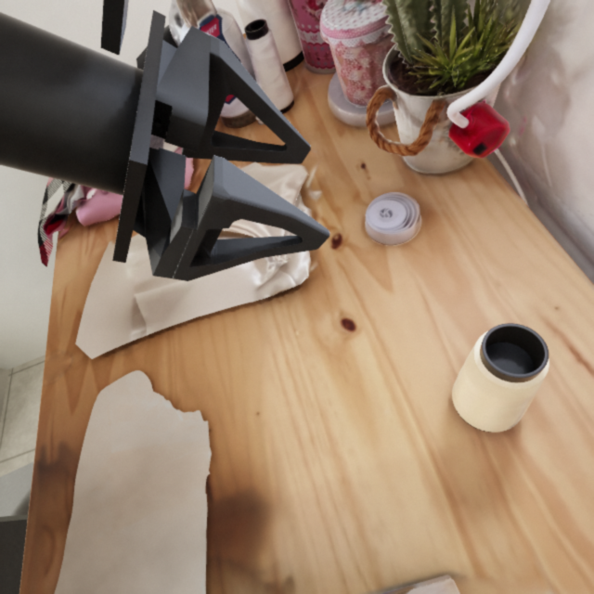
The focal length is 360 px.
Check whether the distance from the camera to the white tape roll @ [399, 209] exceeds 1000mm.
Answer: no
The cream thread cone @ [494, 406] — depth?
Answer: 244mm
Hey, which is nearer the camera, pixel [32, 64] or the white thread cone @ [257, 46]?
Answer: pixel [32, 64]
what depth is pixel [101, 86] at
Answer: 140mm
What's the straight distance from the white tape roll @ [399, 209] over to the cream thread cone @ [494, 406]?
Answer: 232mm
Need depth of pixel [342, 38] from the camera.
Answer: 408mm
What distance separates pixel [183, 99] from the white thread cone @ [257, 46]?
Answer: 415mm
